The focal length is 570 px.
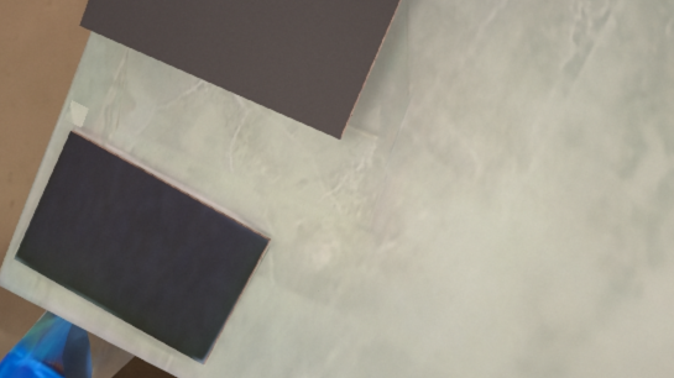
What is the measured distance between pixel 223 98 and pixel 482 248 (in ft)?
1.577

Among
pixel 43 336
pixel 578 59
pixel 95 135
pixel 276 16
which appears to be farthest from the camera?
pixel 43 336

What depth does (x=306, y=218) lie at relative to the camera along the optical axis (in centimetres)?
93.5

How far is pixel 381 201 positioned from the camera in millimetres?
923

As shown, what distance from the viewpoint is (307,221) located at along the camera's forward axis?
936 mm

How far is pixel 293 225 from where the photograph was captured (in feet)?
3.078

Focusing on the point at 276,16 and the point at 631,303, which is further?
the point at 631,303

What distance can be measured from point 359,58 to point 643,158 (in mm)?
476

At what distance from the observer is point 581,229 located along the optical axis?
903mm

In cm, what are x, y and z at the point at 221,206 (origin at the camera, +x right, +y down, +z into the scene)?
(-19.0, 3.0, 94.5)

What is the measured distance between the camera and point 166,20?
0.750 m

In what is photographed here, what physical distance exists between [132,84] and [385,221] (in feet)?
1.537

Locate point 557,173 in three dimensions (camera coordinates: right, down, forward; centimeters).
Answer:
(33.9, -2.4, 89.7)

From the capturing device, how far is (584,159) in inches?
35.09

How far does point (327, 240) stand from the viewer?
3.072ft

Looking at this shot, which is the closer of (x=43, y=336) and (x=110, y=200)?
(x=110, y=200)

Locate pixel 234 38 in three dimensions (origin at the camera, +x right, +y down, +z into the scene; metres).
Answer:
(-0.133, -0.195, 0.746)

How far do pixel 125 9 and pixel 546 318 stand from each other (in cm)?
77.3

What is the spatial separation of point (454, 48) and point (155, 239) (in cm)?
57.2

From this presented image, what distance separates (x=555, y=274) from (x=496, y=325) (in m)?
0.123

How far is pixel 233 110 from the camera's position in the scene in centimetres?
92.6

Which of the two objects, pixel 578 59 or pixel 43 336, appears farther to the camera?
pixel 43 336

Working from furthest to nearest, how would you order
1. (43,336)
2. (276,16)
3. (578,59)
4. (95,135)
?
(43,336) > (95,135) > (578,59) > (276,16)
